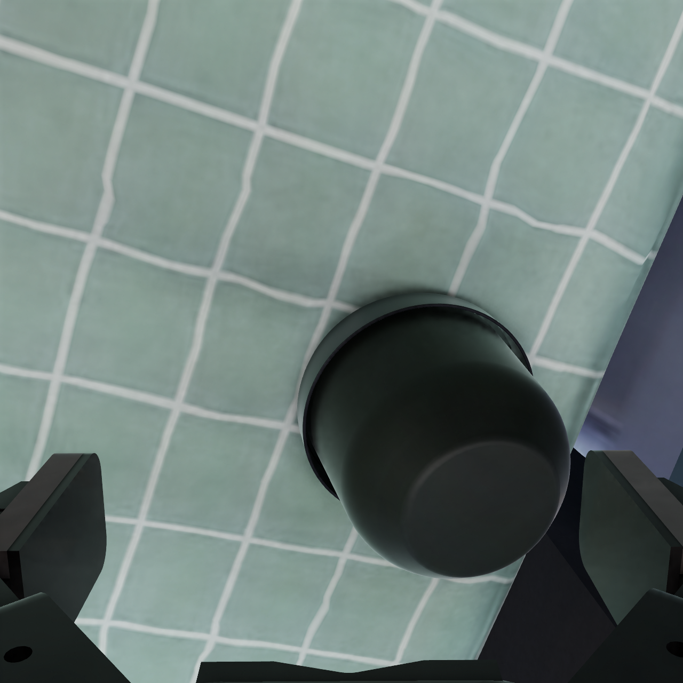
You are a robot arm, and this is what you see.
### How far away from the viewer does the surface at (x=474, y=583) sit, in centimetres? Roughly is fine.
33 cm

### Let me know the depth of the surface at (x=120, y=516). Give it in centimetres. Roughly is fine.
28 cm

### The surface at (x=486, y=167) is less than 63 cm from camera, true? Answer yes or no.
Yes

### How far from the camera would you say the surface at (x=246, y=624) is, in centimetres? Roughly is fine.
32 cm

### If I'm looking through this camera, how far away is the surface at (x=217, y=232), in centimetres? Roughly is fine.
26 cm

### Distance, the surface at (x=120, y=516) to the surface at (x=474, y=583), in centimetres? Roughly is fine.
14 cm

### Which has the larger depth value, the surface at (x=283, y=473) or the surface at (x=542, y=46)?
The surface at (x=283, y=473)

